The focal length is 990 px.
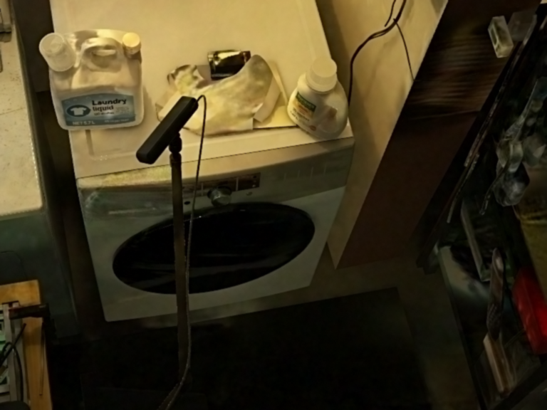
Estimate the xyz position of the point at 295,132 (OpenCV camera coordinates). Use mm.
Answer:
(53, -177, 2437)

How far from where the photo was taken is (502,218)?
2650 mm

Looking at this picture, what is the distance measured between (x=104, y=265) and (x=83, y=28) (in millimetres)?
647

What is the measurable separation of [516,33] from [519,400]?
1.073 m

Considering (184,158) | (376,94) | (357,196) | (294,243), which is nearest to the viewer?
(184,158)

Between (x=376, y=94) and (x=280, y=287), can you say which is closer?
(x=376, y=94)

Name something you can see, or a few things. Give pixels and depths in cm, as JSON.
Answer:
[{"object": "clear measuring cup", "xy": [59, 62], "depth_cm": 219.5}, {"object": "white bottle", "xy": [316, 109], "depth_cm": 234.2}, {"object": "white detergent jug", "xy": [100, 56], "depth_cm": 224.0}, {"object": "washing machine door", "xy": [225, 248], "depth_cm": 266.8}]

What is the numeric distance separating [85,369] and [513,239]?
1.421 meters

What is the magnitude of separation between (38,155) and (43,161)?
192 millimetres

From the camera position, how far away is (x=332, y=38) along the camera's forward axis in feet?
9.534

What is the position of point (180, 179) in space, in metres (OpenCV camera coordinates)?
(-0.194, -0.053, 2.075)

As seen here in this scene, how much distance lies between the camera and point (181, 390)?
191.1cm

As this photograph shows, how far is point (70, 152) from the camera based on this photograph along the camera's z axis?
3507 millimetres

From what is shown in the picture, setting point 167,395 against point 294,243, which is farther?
point 167,395

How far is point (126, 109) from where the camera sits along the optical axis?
232.5 centimetres

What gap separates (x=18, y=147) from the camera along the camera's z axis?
244.7 centimetres

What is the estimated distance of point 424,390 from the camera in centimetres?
322.1

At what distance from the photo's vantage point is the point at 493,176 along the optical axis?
8.710 ft
